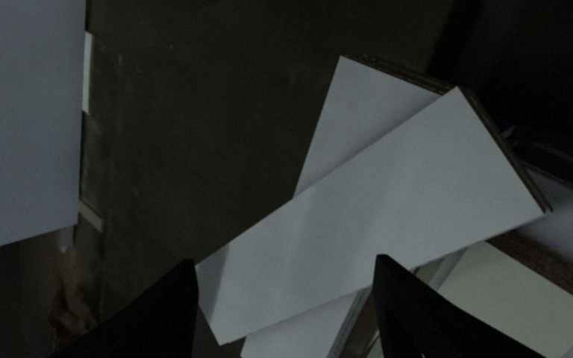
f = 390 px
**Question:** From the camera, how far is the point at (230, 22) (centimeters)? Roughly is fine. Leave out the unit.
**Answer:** 120

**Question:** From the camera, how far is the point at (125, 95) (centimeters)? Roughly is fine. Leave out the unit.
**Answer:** 161

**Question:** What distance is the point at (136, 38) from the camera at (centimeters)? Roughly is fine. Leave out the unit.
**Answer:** 149

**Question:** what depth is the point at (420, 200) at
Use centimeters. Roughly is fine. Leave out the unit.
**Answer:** 39

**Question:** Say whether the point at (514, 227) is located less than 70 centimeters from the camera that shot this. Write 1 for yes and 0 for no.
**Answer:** 1

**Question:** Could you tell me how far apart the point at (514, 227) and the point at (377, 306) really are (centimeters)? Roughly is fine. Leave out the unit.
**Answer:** 31

